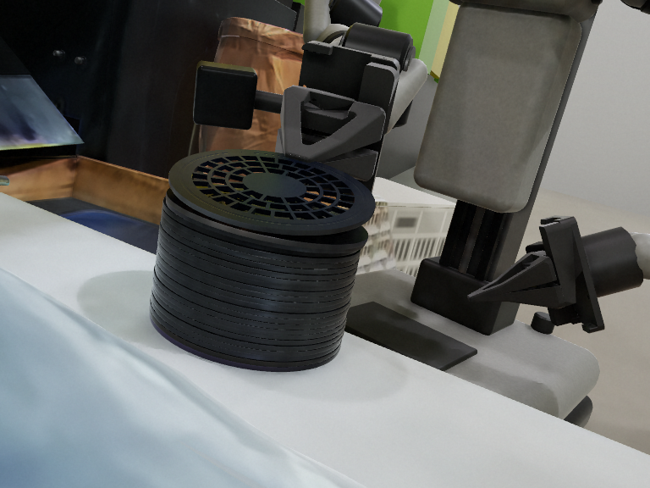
- Compare the surface at (476,346) with the surface at (256,191): which one is closer to the camera?
- the surface at (256,191)
- Could you estimate how far the black slotted disc @ (272,184) is from the camera?
- 29.8 centimeters
- Give the depth of the surface at (548,390) relative to the camera.
- 87.6 centimeters
- Depth check: is the surface at (619,396) in front of the surface at (112,150) from the camera's point of view? Return a boolean.
- false
- What's the depth to the surface at (557,117)?
- 101.6 centimeters
